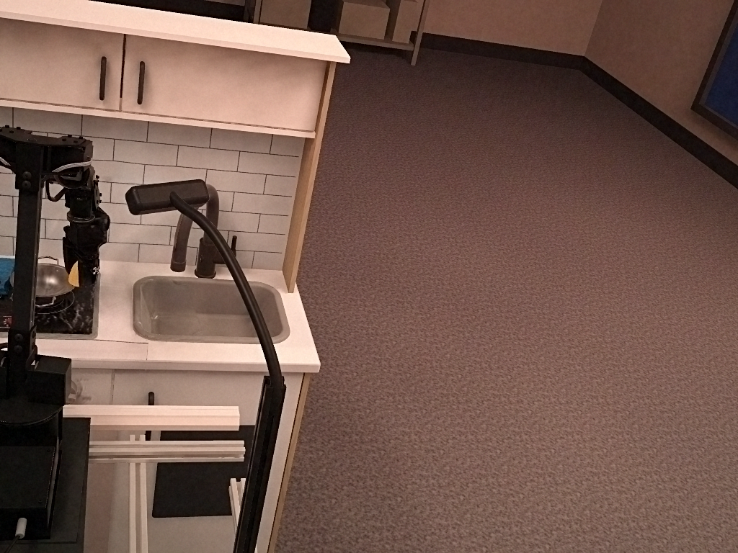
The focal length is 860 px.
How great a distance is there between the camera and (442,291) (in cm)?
293.5

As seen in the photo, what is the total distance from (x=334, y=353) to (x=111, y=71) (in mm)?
1379

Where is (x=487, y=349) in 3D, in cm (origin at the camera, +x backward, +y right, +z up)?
(-267.3, 36.8, -22.7)

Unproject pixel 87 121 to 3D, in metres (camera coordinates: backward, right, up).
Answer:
(-1.331, -0.435, 0.240)

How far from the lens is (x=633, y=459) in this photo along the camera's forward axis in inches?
92.15

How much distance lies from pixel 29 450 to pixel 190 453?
0.204 meters

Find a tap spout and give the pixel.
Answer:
(176, 263)

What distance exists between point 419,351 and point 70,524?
170.3cm

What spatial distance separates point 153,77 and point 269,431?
24.76 inches

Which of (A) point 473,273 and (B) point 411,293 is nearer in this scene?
(B) point 411,293

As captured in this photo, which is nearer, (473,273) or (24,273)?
(24,273)

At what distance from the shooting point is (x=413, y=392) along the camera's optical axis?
7.878 feet

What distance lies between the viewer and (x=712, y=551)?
209.0 cm

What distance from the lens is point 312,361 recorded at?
1331mm

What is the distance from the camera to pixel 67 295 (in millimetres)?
1314

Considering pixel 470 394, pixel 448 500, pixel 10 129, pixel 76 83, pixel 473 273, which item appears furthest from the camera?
pixel 473 273

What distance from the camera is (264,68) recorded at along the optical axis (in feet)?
4.224

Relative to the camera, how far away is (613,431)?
2434 millimetres
